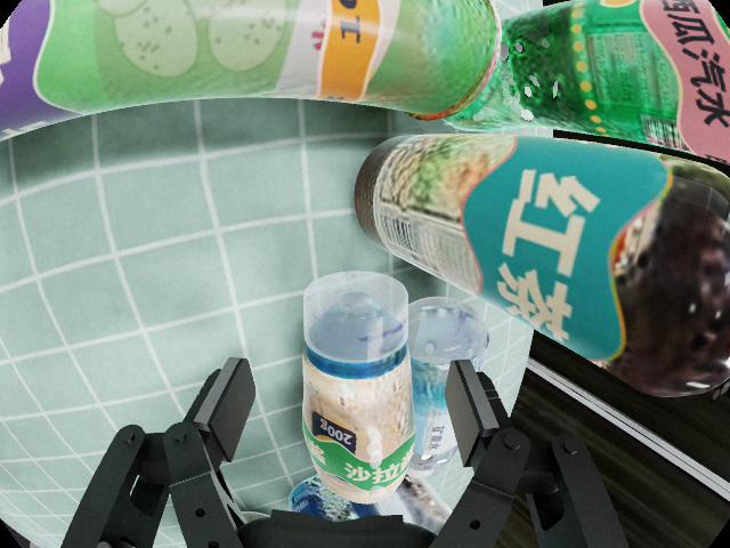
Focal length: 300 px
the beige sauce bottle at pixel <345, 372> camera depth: 5 inches
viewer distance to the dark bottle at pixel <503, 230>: 3 inches
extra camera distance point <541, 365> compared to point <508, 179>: 22 inches
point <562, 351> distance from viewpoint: 22 inches
